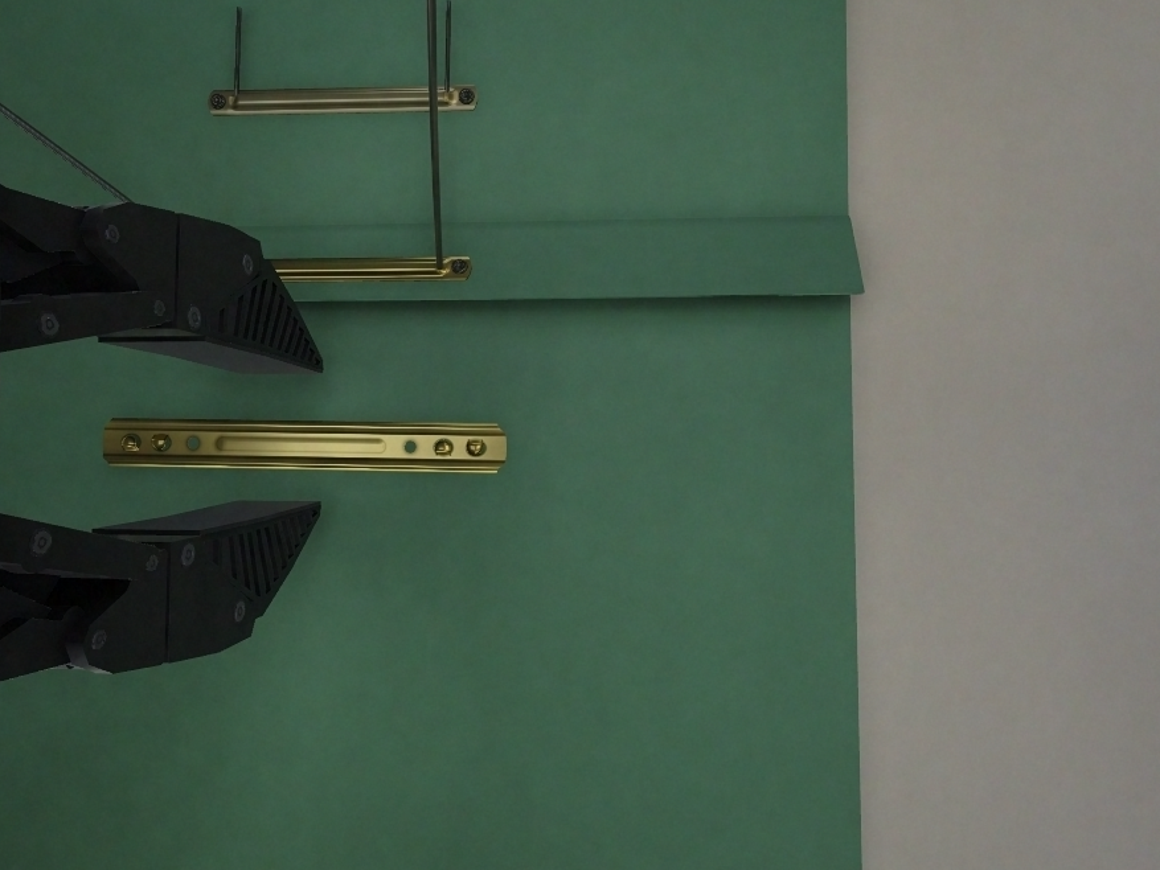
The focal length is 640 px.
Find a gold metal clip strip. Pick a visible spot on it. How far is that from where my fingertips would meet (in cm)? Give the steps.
Where the fingertips would meet: pixel (282, 437), depth ≈ 20.4 cm
Gold metal clip strip: pixel (290, 440), depth ≈ 22.6 cm
Ahead = object depth − fingertip depth = 22.6 − 20.4 = 2.2 cm
Right of the fingertips ≈ -0.6 cm
Down from the fingertips ≈ 0.2 cm
Total distance = √(ahead² + right² + down²) = √(2.2² + (-0.6)² + 0.2²) = 2.3 cm
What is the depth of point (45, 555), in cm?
9.5
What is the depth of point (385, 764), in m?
0.22
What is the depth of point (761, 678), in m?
0.21
